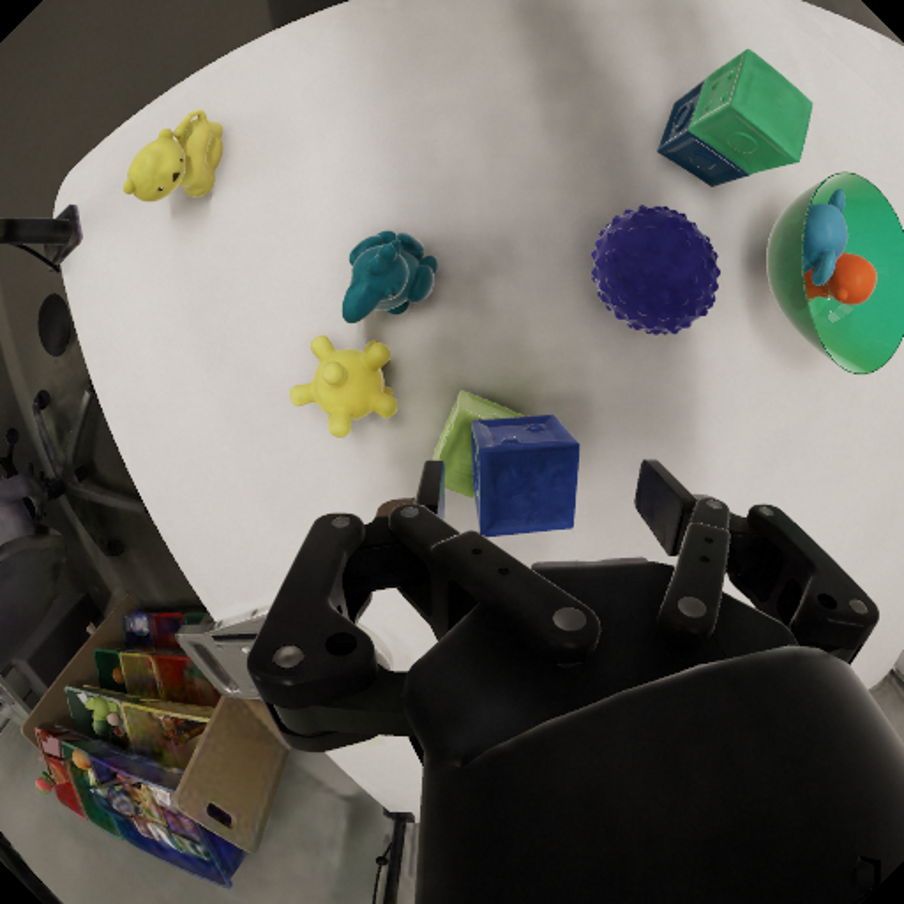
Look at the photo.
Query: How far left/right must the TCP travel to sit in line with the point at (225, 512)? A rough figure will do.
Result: left: 26 centimetres
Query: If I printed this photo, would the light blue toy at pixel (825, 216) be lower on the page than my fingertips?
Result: no
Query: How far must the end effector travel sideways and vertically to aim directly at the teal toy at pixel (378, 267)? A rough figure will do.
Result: left: 8 centimetres / up: 8 centimetres
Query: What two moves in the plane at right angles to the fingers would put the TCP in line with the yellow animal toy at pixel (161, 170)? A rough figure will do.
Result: left: 23 centimetres / up: 17 centimetres
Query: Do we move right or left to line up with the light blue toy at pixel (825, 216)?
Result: right
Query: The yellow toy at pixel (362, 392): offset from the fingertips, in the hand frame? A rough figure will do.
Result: left: 10 centimetres / up: 1 centimetre / forward: 10 centimetres
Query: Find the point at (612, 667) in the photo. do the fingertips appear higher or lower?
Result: higher
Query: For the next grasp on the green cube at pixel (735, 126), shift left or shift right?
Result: right
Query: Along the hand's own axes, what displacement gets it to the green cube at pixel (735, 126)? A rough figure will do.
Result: right: 12 centimetres / up: 19 centimetres / forward: 6 centimetres
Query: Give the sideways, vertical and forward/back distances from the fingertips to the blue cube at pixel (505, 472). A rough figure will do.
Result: left: 1 centimetre / down: 2 centimetres / forward: 5 centimetres
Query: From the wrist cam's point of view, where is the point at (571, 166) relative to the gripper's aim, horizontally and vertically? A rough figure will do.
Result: right: 5 centimetres / up: 17 centimetres
